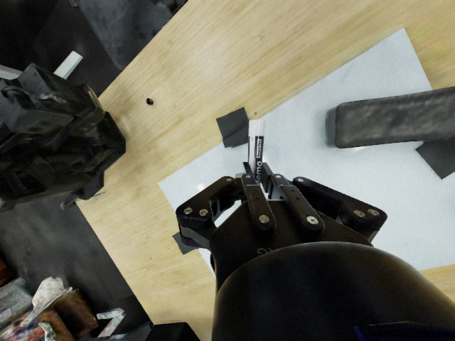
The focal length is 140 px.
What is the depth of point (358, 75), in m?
0.165
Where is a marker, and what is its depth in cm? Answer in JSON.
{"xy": [256, 163], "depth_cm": 15.4}
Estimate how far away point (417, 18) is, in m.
0.148
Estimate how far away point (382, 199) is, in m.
0.184
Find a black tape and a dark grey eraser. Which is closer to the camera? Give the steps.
Black tape: pixel (229, 128), depth ≈ 21.6 cm
Dark grey eraser: pixel (439, 123), depth ≈ 13.5 cm
Comparison: 13.5 < 21.6
Closer to the camera: dark grey eraser
